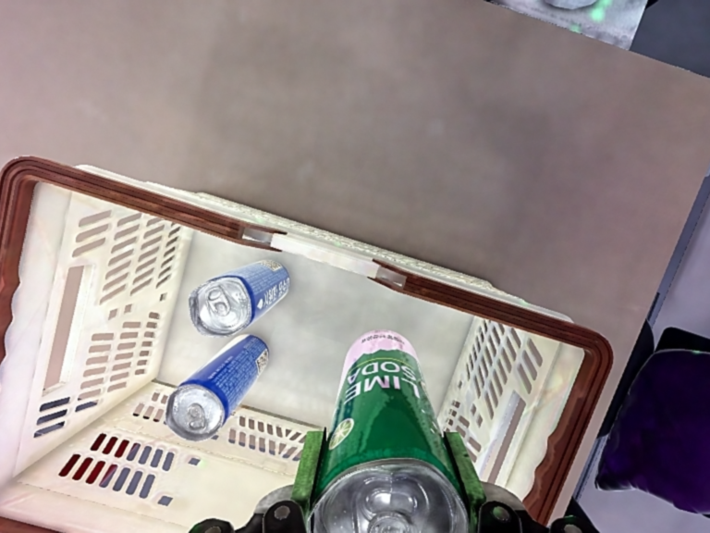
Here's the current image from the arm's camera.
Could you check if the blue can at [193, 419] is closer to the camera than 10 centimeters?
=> No.
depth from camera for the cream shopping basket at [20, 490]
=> Around 25.6 centimeters.
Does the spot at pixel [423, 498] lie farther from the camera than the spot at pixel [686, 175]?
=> No.
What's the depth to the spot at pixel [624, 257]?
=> Around 39.1 centimeters.
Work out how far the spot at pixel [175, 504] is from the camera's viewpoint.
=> Around 27.5 centimeters.
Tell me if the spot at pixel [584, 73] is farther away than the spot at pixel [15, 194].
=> Yes.
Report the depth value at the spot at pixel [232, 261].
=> Around 40.4 centimeters.
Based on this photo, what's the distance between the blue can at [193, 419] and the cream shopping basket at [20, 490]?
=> Around 11.9 centimeters.
